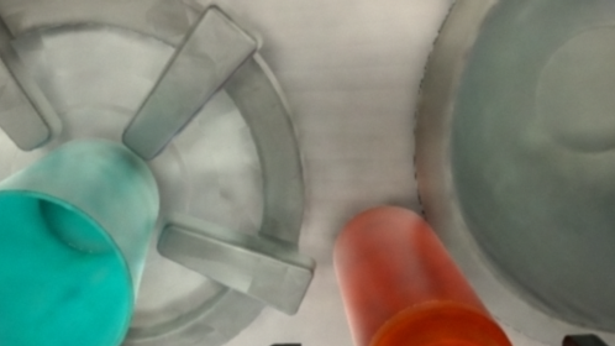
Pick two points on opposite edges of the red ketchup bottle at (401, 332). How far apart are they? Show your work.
Actual span: about 3.3 cm
Edges: (354, 345), (489, 311)
Apparent span = sqrt((489 - 354)^2 + (345 - 311)^2) = 139 px
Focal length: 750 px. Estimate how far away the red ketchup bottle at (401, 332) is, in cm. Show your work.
Distance from the camera = focal length * actual span / apparent span = 750 * 3.3 / 139 = 17.8 cm
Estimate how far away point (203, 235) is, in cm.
22.2
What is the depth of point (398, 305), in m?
0.171
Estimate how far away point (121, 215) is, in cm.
17.9
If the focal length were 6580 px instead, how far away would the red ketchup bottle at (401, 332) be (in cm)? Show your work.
Distance from the camera = focal length * actual span / apparent span = 6580 * 3.3 / 139 = 156.2 cm
